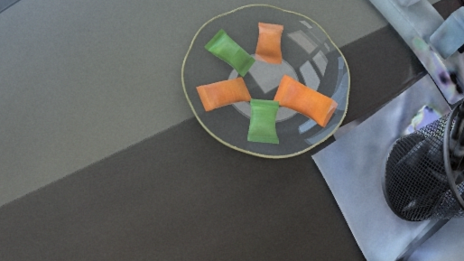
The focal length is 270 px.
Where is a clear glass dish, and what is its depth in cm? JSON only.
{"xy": [229, 125], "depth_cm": 23.2}
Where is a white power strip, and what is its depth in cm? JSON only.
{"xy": [413, 19], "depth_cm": 25.4}
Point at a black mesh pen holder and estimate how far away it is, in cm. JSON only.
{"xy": [387, 168], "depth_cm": 21.9}
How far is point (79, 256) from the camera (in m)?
0.203
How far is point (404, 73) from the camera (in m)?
0.261
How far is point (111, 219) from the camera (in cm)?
21.6
